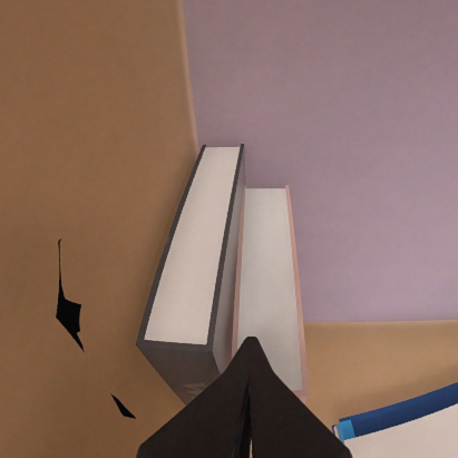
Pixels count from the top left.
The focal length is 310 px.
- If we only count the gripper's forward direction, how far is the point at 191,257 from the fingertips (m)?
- 0.033 m
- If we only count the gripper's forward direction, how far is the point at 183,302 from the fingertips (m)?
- 0.010 m
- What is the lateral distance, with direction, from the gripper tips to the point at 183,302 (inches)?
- 1.1 in to the left
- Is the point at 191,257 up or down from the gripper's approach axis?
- up
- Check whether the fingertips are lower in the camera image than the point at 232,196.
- yes
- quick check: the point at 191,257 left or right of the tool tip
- left
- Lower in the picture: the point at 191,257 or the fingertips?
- the fingertips
